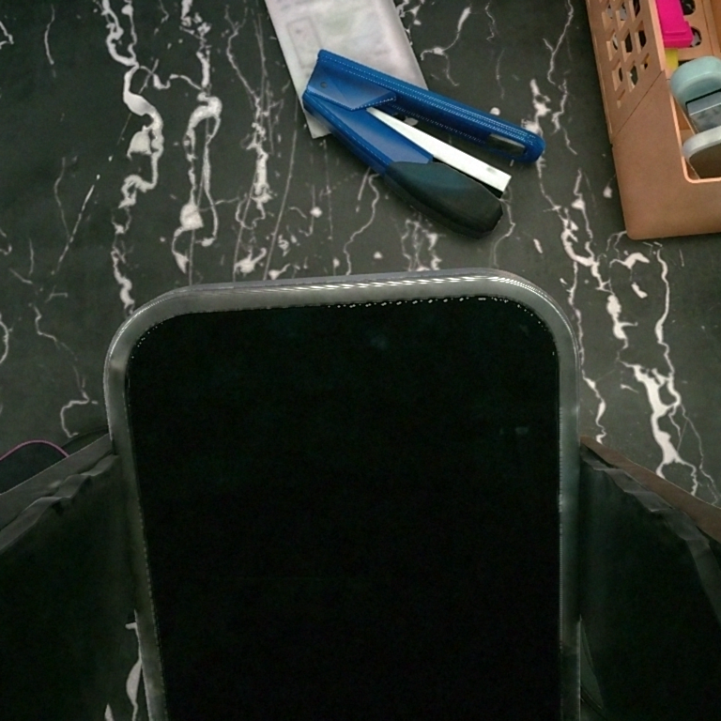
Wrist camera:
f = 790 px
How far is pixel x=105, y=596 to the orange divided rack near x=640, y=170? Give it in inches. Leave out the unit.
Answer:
17
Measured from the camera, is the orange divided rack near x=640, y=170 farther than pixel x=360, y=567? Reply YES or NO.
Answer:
YES
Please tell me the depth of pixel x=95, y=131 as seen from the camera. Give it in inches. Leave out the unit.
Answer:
20
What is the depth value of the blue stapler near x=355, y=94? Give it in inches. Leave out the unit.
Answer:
19
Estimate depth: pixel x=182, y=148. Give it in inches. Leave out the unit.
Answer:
20
